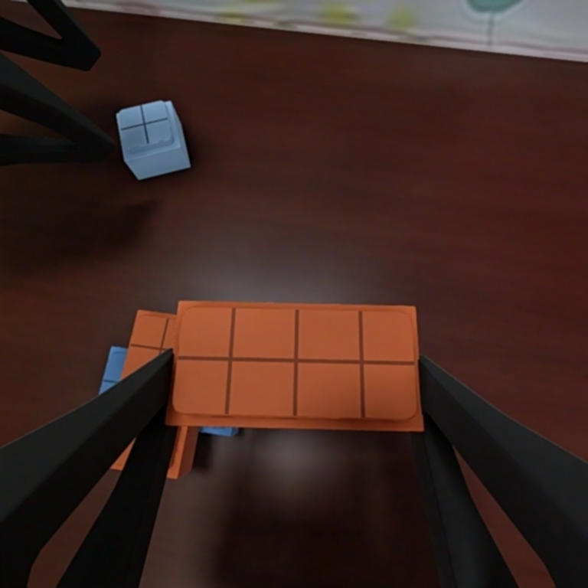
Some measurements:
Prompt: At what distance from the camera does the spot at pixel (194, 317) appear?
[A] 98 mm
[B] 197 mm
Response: A

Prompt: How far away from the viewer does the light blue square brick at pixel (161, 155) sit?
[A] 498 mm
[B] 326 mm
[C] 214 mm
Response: C

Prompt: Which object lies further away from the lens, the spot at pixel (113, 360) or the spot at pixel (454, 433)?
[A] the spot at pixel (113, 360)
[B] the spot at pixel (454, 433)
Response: A

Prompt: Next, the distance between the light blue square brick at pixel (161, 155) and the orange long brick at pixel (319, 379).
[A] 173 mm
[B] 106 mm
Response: A

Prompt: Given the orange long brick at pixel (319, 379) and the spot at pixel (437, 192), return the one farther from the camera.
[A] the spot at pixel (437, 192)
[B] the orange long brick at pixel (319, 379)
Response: A

